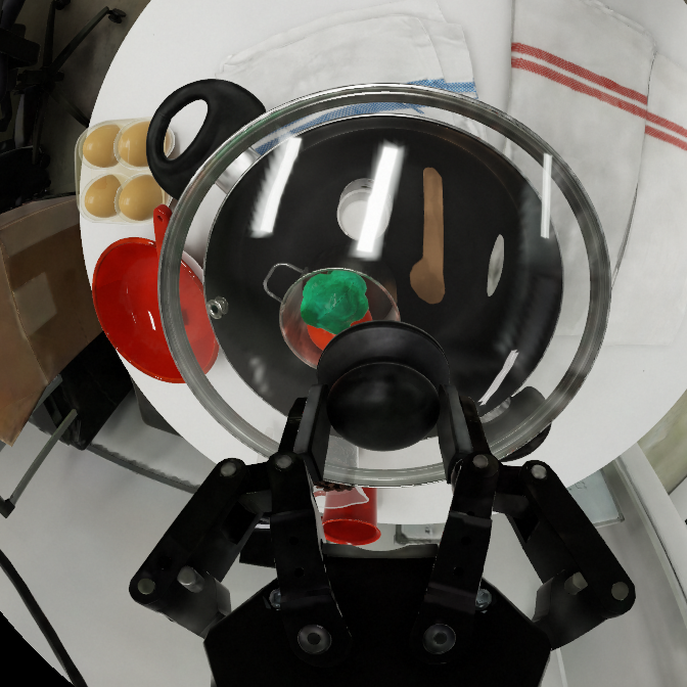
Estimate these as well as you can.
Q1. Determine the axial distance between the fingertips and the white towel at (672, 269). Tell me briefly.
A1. Close to 17.5 centimeters.

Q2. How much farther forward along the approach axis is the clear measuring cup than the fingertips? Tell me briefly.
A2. Still 10.7 centimeters.

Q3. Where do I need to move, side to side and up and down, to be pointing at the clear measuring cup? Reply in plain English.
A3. Needs 8.0 centimeters to the left and 27.9 centimeters down to point at the clear measuring cup.

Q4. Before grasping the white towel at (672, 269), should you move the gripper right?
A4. Yes.

